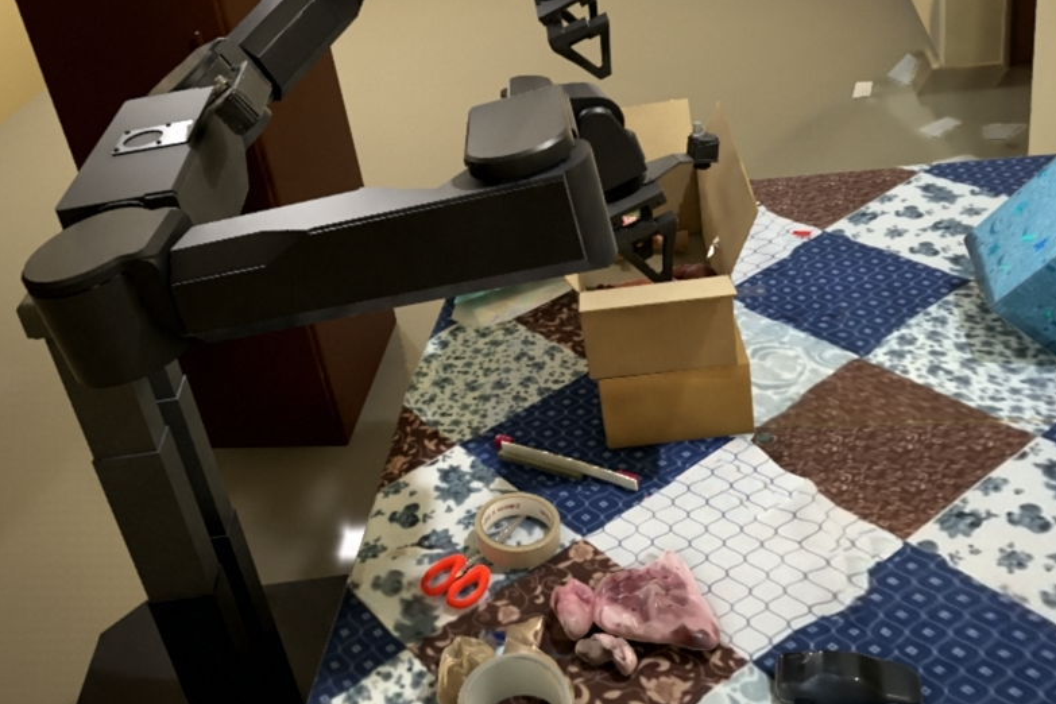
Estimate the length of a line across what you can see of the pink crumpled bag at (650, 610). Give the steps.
Actual size ≈ 11.8 cm
Edge pixels: (569, 636), (701, 595)
Size in the image = √((701 - 569)² + (636 - 595)²) = 138 px
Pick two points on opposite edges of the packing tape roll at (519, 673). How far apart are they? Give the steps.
Actual size ≈ 8.7 cm
Edge pixels: (457, 701), (570, 701)
Size in the image = 570 - 457 = 113 px
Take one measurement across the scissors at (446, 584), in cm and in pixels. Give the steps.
Actual size ≈ 6.3 cm
Edge pixels: (423, 592), (489, 572)
Size in the image = √((489 - 423)² + (592 - 572)²) = 69 px
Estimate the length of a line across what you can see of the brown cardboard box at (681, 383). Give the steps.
Actual size ≈ 14.9 cm
Edge pixels: (600, 394), (751, 375)
Size in the image = √((751 - 600)² + (394 - 375)²) = 152 px
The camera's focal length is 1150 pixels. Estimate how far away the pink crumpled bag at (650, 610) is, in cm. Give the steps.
Depth = focal length × actual size / size in the image = 1150 × 11.8 / 138 = 98.3 cm
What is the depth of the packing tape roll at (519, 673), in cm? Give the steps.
Depth = focal length × actual size / size in the image = 1150 × 8.7 / 113 = 88.5 cm
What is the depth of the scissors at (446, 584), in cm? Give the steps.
Depth = focal length × actual size / size in the image = 1150 × 6.3 / 69 = 105.0 cm
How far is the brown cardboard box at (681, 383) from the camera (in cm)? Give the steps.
Depth = focal length × actual size / size in the image = 1150 × 14.9 / 152 = 112.7 cm
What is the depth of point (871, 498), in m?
1.068
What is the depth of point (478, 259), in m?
0.837
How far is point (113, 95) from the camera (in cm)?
212.7
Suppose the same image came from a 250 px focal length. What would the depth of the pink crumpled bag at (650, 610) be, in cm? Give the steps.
Depth = focal length × actual size / size in the image = 250 × 11.8 / 138 = 21.4 cm
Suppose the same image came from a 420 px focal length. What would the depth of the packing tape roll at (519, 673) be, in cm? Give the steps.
Depth = focal length × actual size / size in the image = 420 × 8.7 / 113 = 32.3 cm
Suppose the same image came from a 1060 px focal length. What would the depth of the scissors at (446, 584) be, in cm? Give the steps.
Depth = focal length × actual size / size in the image = 1060 × 6.3 / 69 = 96.8 cm
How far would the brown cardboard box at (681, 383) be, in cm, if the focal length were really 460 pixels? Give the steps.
Depth = focal length × actual size / size in the image = 460 × 14.9 / 152 = 45.1 cm
